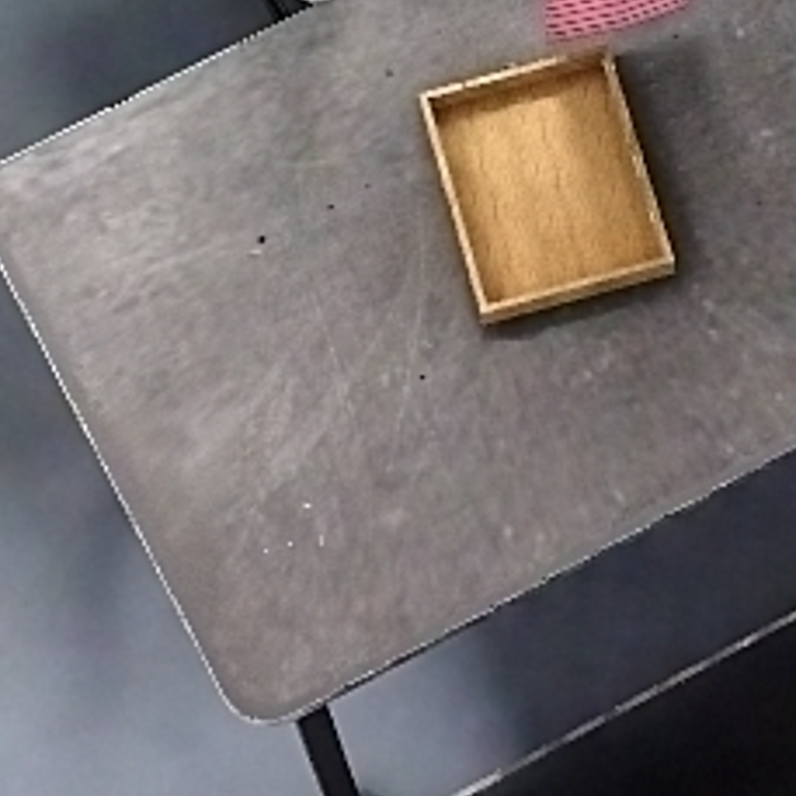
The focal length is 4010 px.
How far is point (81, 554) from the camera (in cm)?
535.6
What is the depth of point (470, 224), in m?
4.71
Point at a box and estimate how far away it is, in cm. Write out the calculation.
Position in the image: (554, 130)
Edges: (513, 63), (580, 298)
Apparent size = sqrt((580 - 513)**2 + (298 - 63)**2) = 244 px
Actual size ~ 30.3 cm
Depth = focal length * actual size / apparent size = 4010 * 30.3 / 244 = 498.0 cm
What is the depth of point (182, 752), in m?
5.24
